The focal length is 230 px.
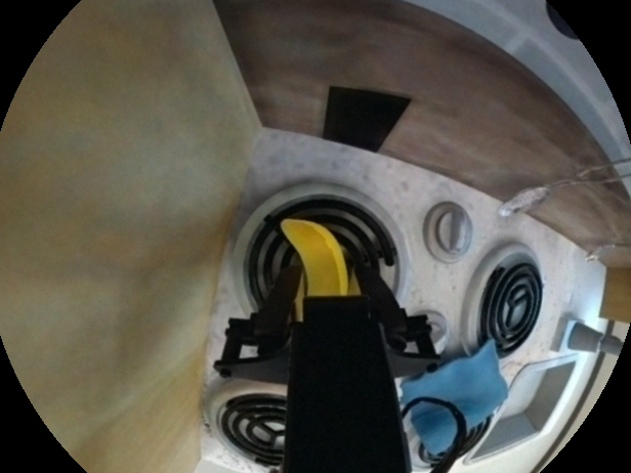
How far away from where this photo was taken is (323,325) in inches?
2.55

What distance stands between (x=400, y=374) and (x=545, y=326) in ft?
0.94

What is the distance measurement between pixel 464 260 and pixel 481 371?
11.2 centimetres

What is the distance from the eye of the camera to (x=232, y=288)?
170 mm

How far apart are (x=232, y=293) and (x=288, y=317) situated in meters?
0.09

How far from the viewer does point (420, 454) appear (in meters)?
0.14

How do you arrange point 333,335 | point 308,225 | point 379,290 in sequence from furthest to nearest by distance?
point 308,225 → point 379,290 → point 333,335

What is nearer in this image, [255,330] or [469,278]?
[255,330]

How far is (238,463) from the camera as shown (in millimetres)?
159

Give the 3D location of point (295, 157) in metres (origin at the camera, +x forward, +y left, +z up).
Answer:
(0.176, 0.016, 0.064)

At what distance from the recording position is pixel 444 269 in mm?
173

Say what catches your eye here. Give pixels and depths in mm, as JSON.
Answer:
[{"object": "stove knob", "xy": [451, 225], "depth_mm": 163}, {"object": "yellow banana", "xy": [331, 267], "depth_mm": 126}]

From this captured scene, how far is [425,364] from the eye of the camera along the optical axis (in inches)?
3.16

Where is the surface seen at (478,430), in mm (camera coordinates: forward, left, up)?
(147, -194, -231)

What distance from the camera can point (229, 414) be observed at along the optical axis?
0.15m

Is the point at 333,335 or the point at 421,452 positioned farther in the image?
the point at 421,452

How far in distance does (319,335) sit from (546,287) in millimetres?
311

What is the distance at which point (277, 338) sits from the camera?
87mm
